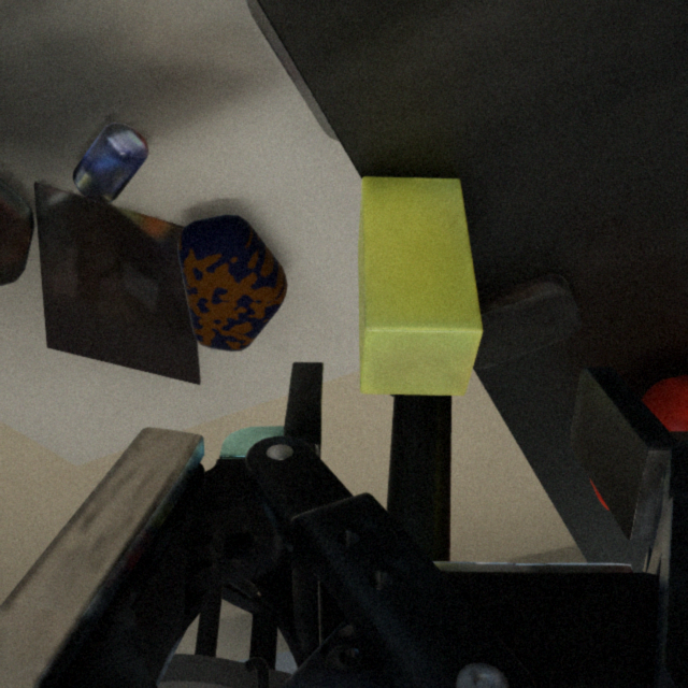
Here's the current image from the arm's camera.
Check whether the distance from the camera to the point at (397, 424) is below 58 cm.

yes

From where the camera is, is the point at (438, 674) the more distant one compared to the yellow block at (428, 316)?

no

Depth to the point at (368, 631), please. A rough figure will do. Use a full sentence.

In camera coordinates, the point at (368, 631) has a depth of 8 cm.

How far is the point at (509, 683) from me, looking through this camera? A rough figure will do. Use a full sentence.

The distance between the lens and the point at (509, 683) is 7 cm.

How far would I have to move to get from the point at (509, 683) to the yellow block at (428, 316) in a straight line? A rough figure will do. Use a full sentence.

The yellow block at (428, 316) lies at a distance from the point at (509, 683) of about 12 cm.

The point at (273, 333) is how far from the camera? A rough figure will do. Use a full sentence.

Measured from the camera, the point at (273, 333) is 139 cm away.

